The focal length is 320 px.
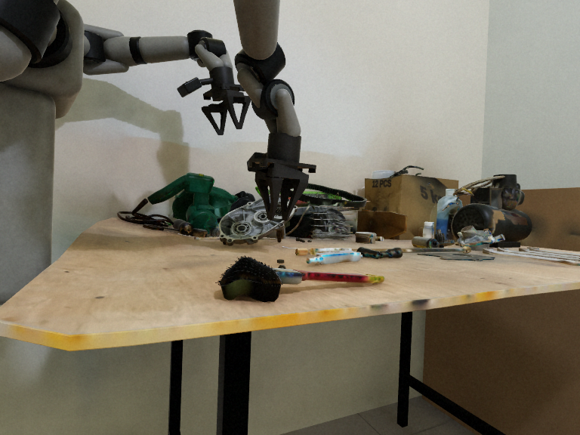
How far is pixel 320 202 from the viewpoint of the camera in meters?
0.961

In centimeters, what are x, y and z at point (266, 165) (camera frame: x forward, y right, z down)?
(50.5, -3.7, -8.1)

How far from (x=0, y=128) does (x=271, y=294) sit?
1.324 ft

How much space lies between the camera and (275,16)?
413mm

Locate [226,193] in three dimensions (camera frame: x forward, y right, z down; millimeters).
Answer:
(996, -195, -74)

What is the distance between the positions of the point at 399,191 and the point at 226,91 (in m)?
0.661

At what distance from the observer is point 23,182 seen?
0.413 meters

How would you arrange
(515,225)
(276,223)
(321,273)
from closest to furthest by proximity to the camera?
(321,273), (276,223), (515,225)

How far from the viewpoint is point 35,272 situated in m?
0.425

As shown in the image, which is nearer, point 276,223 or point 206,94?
point 276,223

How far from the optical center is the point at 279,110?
0.506m

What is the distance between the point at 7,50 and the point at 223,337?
37.2cm

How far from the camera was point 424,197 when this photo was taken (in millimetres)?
1124

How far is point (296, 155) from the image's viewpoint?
1.760 feet

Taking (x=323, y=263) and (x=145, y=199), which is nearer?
(x=323, y=263)

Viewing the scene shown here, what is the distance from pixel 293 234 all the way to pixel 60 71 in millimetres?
728

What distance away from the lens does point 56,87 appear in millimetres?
427
